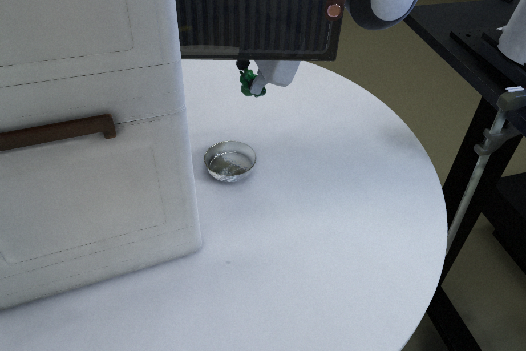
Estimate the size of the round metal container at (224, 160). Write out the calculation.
Actual size ~ 9.3 cm
Edges: (204, 161), (256, 161)
Size in the image = 256 - 204 = 52 px
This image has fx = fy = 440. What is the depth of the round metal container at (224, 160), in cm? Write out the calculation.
Distance from the camera = focal length * actual size / size in the image = 440 * 9.3 / 52 = 78.7 cm
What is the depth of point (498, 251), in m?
1.626
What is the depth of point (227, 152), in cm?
85.4
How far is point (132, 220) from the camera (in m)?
0.585
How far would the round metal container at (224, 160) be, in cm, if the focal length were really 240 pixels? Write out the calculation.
Distance from the camera = focal length * actual size / size in the image = 240 * 9.3 / 52 = 42.9 cm
